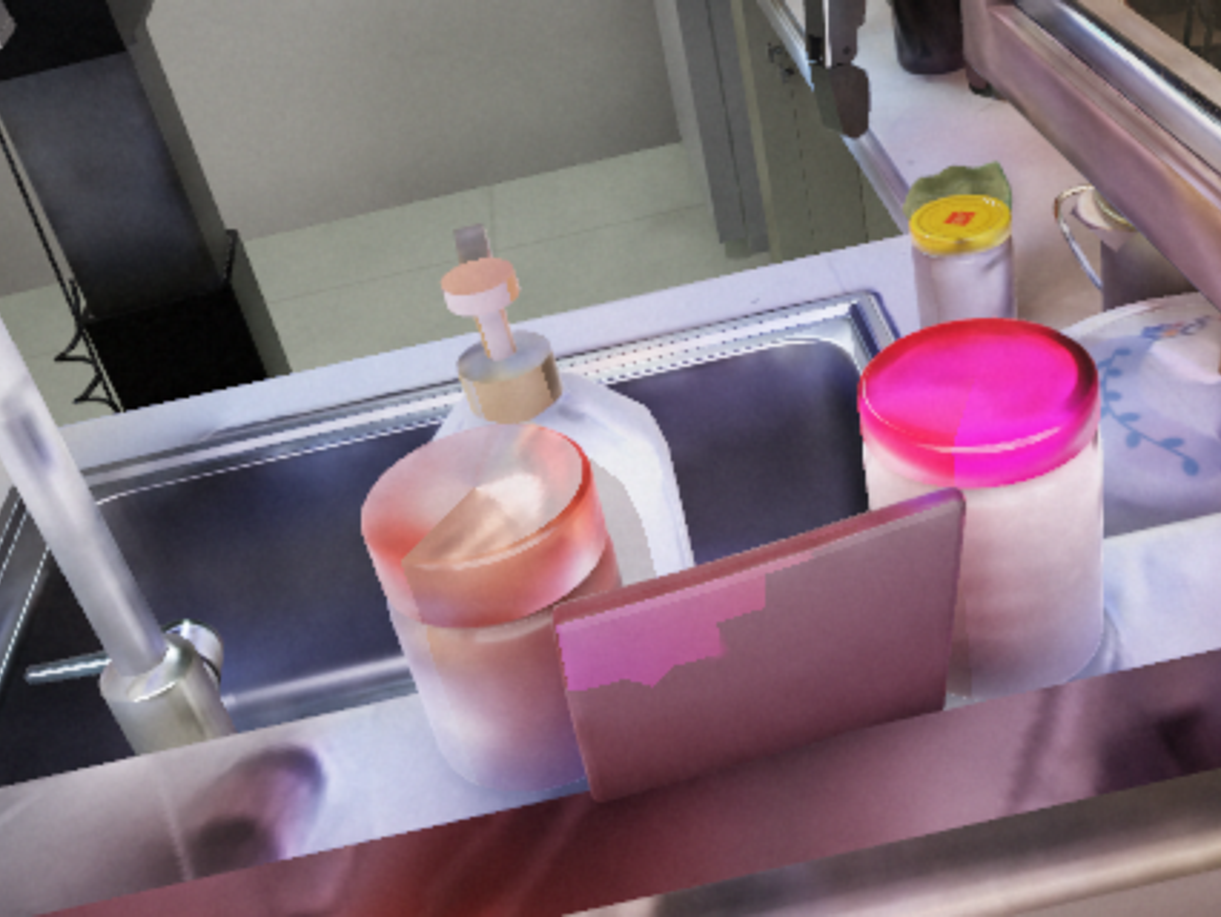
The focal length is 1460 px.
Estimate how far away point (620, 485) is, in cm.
56.8
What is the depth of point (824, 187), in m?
1.824
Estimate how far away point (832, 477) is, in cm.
111.0
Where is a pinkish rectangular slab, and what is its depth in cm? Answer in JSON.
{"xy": [674, 657], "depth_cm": 44.0}
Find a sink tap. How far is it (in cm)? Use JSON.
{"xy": [173, 683], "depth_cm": 71.4}
